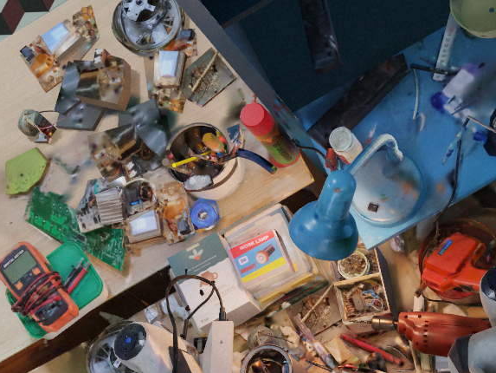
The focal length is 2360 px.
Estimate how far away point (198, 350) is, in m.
4.268
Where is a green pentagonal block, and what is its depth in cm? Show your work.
Position in the image: (17, 179)
Endpoints: (5, 184), (49, 162)
Size in the image = √((49 − 5)² + (184 − 162)²) = 49 px
True size ≈ 9.7 cm
Depth = focal length × true size ÷ size in the image = 2360 × 9.7 ÷ 49 = 467.2 cm
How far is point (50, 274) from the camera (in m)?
4.414
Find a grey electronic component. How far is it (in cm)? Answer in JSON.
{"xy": [97, 204], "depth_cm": 449.0}
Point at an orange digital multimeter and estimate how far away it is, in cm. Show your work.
Position in the image: (54, 303)
Endpoints: (41, 277), (78, 312)
Size in the image = √((78 − 41)² + (312 − 277)²) = 51 px
True size ≈ 9.6 cm
Depth = focal length × true size ÷ size in the image = 2360 × 9.6 ÷ 51 = 444.2 cm
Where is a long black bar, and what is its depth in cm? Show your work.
Position in the image: (350, 114)
Endpoints: (316, 142), (405, 58)
Size in the image = √((405 − 316)² + (142 − 58)²) = 122 px
True size ≈ 22.2 cm
Depth = focal length × true size ÷ size in the image = 2360 × 22.2 ÷ 122 = 429.4 cm
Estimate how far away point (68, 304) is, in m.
4.398
